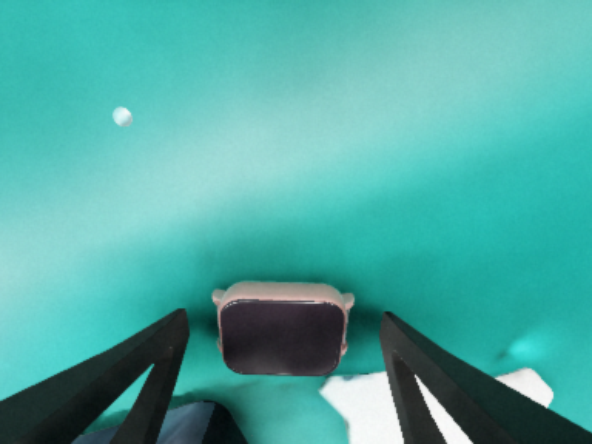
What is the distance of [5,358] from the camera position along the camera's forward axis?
0.125 m

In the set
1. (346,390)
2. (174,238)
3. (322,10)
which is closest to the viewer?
(322,10)

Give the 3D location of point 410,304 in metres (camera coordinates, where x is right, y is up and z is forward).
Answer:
(0.047, -0.034, 0.114)

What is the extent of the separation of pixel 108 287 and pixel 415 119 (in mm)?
128

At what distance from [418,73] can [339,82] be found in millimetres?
23

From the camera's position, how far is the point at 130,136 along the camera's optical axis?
0.087 m

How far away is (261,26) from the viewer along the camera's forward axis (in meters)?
0.076

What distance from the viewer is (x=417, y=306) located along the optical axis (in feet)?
0.374

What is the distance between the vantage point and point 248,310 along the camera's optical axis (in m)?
0.097

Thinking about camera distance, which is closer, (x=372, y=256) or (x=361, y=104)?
(x=361, y=104)

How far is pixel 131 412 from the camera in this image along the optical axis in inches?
3.46

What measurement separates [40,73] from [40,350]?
11.6cm

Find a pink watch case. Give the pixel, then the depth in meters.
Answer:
(302,330), 0.101 meters

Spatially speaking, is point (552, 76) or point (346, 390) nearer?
point (552, 76)

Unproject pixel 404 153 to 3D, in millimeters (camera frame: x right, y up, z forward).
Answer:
(35, 22, 90)

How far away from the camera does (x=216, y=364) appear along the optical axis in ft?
0.416

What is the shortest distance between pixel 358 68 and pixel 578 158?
78 millimetres

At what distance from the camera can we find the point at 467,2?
0.074 metres
